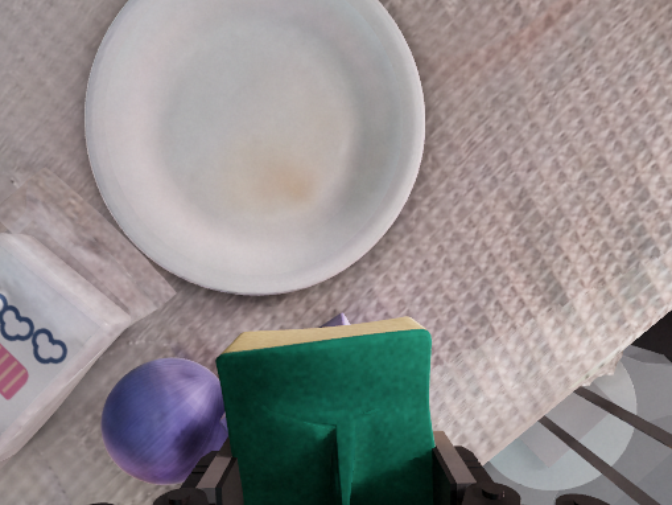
Between point x=318, y=222 and the white packet at x=78, y=272, what's the distance, in cm? Number only.
Answer: 12.6
How much is the distance from point x=214, y=15 to the white plate at x=304, y=109, in cm? Number only.
Answer: 6.6
Judging from the image, how far is point x=394, y=27 from point x=386, y=456, in cm? Number only.
Answer: 20.6
Tell me the distance from the camera to the white packet at x=78, y=272. Answer in cm. Number only.
Answer: 22.8
Point x=516, y=366 is how far from point x=229, y=311, in cm? Number only.
Answer: 16.6
What distance is the white plate at x=304, y=109 from the camera at, in cm? Number only.
Answer: 25.1
quick check: point x=214, y=15 or point x=386, y=456 closer to cam?
Answer: point x=386, y=456
